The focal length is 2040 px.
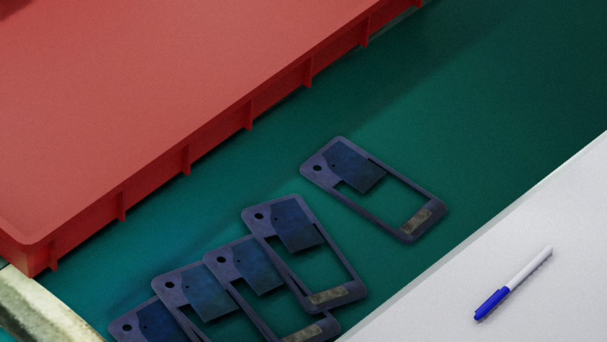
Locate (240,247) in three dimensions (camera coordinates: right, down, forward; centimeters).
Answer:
(-7.0, 8.5, 226.9)

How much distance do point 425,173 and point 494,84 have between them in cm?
17.7

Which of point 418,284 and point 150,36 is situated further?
point 150,36

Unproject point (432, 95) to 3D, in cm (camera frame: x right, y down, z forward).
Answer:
(15.6, -9.1, 246.5)

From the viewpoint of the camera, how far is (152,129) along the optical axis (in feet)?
7.78

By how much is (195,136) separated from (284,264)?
0.578 feet

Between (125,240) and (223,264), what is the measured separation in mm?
117

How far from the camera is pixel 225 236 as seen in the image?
229.2 cm

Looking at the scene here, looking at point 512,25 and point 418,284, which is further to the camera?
point 512,25

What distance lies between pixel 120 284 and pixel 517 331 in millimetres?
436

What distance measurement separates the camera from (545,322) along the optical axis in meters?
2.21

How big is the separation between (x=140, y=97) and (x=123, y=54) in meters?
0.08

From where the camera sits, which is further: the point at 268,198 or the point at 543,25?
the point at 543,25

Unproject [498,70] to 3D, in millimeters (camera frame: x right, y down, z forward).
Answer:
(239, -123, 2501)

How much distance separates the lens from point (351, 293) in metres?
2.24

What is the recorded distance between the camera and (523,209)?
2.32 meters

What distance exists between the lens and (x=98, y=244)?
2.27 metres

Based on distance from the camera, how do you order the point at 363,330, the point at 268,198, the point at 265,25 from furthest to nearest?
the point at 265,25 > the point at 268,198 > the point at 363,330

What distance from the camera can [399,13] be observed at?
253.4cm

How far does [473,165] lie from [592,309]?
255mm

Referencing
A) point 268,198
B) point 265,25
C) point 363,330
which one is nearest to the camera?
point 363,330

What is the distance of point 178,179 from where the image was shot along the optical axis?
234.6 centimetres

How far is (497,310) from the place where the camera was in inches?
87.26
